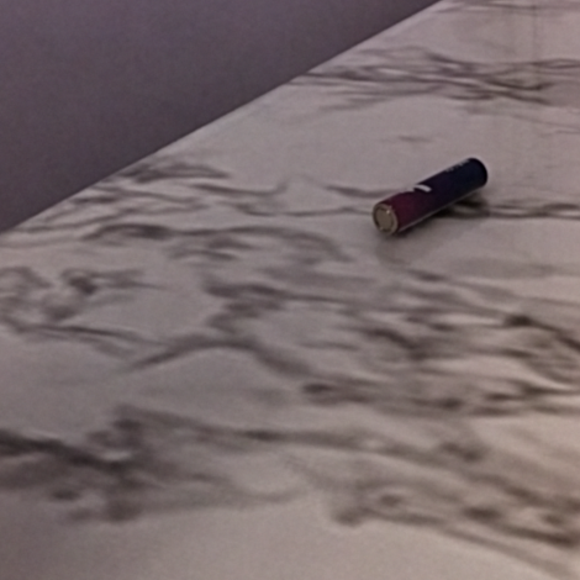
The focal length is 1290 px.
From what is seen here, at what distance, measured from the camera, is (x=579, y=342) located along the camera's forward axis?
11.74 inches

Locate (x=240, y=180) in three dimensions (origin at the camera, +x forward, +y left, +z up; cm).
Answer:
(43.0, 1.7, 3.6)

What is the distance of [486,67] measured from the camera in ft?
1.712

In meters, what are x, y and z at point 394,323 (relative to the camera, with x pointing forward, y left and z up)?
(0.319, -0.026, -0.008)

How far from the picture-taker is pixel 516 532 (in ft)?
0.772

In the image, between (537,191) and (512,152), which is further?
(512,152)

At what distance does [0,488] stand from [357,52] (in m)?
0.343

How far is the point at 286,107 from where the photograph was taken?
50.1cm

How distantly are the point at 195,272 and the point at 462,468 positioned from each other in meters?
0.129

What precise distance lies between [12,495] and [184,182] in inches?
7.32

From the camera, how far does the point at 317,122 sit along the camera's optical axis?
479 millimetres

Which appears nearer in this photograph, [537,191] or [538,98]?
[537,191]

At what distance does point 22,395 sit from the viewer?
1.010 ft

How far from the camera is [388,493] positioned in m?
0.252

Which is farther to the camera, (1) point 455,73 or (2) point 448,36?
(2) point 448,36

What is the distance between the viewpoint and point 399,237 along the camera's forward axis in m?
0.369

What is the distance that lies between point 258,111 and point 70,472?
254 mm
